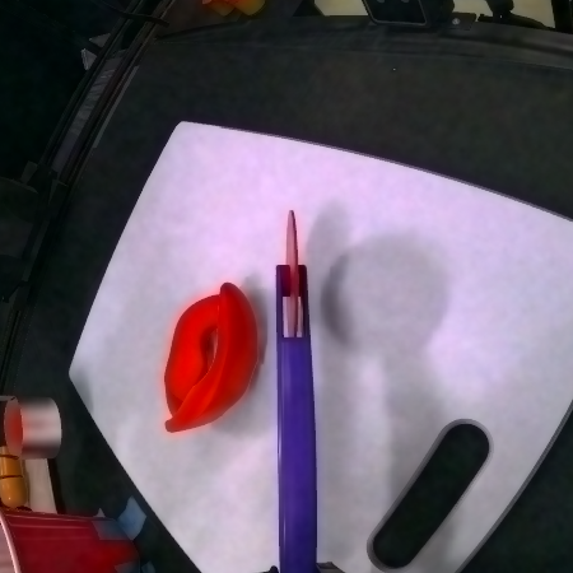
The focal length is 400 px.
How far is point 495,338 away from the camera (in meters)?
0.152

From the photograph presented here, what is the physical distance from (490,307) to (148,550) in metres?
0.289

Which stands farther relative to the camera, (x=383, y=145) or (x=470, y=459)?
(x=383, y=145)

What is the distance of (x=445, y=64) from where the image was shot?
201 mm

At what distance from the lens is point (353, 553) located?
163 mm

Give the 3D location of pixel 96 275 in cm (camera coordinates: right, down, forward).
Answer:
(-19.4, -1.2, 37.9)

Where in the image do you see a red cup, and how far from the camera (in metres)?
(79,568), 0.200 metres

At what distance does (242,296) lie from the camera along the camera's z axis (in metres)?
0.217

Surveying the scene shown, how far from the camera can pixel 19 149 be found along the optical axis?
0.608 metres

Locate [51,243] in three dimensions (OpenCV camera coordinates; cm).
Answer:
(-32.8, -6.1, 49.4)

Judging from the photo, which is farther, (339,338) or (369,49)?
(369,49)

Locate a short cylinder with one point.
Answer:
(24, 431)

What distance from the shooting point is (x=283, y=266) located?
16.9 cm

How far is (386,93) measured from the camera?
0.222 meters

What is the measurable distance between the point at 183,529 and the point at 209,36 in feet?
1.513

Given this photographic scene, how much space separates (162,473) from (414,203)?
0.773 ft

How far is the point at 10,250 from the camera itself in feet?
1.478

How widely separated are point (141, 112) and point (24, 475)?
48.2cm

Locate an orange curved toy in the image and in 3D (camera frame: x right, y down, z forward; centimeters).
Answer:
[219,312], at (-3.3, 1.3, 19.8)

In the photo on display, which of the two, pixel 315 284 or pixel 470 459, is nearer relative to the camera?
pixel 470 459
